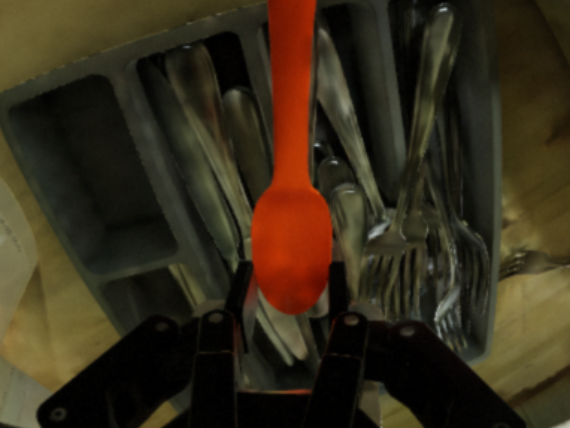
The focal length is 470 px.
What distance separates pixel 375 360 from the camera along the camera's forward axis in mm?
145

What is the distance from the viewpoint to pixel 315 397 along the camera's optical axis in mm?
114

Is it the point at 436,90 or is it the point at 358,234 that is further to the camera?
the point at 358,234

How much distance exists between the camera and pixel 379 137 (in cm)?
25.6

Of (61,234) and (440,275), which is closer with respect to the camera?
(61,234)

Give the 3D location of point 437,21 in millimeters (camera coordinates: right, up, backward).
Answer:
(73, 93, -203)

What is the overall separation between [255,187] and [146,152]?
0.065 meters

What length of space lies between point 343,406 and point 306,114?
0.097 meters

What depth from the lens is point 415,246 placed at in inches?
11.54

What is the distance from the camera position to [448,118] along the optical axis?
9.90 inches

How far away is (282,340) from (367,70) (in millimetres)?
201

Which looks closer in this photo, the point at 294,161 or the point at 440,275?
the point at 294,161

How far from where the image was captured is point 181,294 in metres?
0.328

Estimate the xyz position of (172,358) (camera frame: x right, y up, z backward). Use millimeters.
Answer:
(-38, -48, -149)

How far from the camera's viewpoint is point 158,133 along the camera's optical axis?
237 mm

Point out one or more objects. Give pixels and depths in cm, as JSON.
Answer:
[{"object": "knife", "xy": [178, 128], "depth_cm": 23.8}, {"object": "metal fork", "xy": [445, 26], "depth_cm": 20.3}]

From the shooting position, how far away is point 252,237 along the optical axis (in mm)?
184

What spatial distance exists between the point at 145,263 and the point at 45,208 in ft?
0.213
